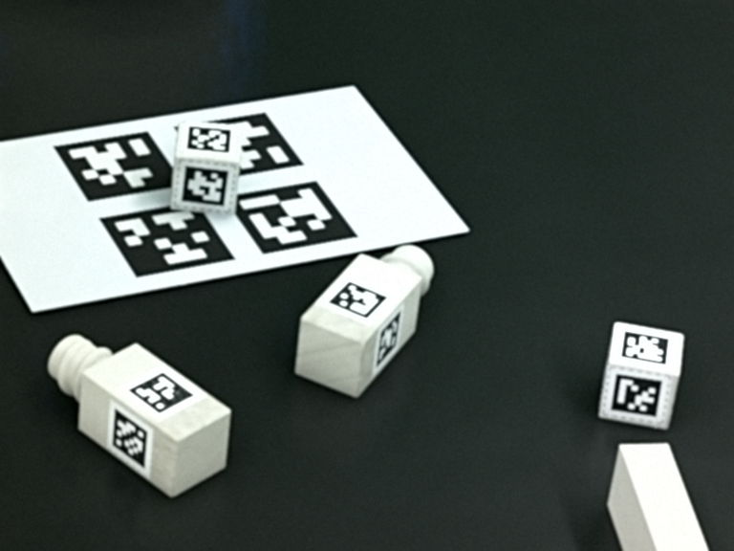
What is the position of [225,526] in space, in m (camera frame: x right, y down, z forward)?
(-0.056, 0.099, 1.094)

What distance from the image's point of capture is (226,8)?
141.7 centimetres

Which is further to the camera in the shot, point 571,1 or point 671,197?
point 571,1

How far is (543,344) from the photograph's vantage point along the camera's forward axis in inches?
47.76

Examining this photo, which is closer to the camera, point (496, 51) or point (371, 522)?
point (371, 522)

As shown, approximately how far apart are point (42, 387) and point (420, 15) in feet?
1.21

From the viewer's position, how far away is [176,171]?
1.25 m

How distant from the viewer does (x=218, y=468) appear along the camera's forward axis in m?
1.12

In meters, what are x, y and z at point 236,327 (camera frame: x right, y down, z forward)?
(-0.056, 0.023, 1.200)

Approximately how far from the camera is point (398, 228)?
1269 mm

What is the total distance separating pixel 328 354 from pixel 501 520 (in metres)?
0.11

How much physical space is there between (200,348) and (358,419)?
0.08m

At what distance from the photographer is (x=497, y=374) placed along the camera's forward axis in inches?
46.94

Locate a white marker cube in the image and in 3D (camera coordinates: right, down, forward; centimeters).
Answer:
[645, 385], at (11.7, 4.6, 116.0)

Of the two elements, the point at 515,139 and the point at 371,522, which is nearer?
the point at 371,522

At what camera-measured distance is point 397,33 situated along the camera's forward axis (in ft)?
4.64

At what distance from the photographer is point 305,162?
4.280 ft

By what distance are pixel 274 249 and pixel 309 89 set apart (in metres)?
0.14
